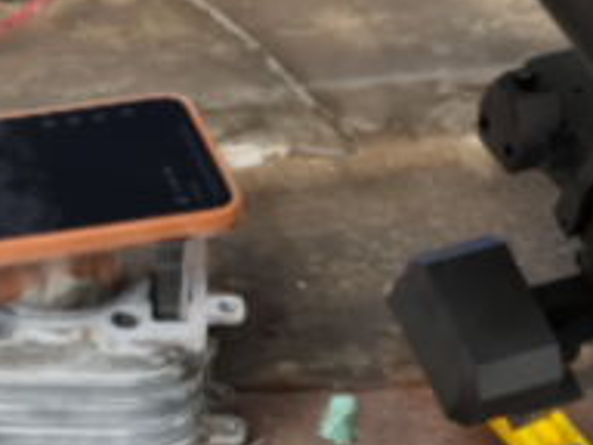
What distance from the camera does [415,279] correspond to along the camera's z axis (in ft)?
5.096

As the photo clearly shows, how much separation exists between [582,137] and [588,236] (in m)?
0.036

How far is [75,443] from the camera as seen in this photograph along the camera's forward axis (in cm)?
167.7

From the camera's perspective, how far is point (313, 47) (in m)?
1.870

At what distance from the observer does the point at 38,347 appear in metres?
1.671

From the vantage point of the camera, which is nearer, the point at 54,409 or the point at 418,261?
the point at 418,261

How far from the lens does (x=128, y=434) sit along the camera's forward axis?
66.26 inches

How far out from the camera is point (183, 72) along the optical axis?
1.850m

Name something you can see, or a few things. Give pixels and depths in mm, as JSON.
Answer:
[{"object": "phone", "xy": [165, 174], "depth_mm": 1684}]

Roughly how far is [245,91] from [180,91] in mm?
27

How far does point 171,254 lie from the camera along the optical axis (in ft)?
5.684

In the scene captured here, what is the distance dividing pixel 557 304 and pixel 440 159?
0.318 m

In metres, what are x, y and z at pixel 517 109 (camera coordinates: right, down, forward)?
(0.078, -0.040, 1.564)

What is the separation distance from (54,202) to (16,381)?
0.069m

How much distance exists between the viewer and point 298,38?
1.874 meters

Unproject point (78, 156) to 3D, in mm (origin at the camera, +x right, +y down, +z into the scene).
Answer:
(-83, -25, 1690)
